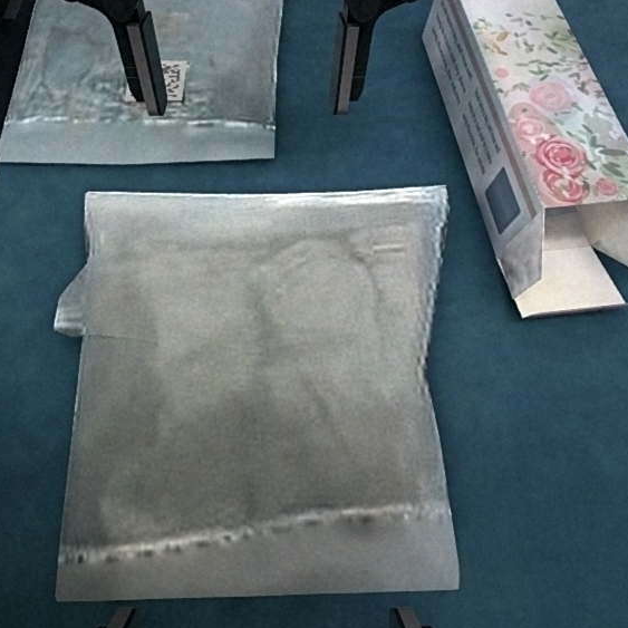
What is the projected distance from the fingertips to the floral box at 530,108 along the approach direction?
7.6 centimeters

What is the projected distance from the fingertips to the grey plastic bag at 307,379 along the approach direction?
4.8 centimeters

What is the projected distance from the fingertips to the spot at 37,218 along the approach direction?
10.4 centimeters

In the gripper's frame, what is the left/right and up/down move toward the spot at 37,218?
14.1 centimeters left; 16.8 centimeters up

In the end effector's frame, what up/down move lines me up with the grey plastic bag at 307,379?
7.9 centimeters up

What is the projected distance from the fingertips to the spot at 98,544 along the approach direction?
3.0 centimeters

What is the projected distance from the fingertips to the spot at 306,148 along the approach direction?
12.4 centimeters

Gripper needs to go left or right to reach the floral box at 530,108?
Right

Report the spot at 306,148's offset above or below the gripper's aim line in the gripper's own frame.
21.7 centimeters up

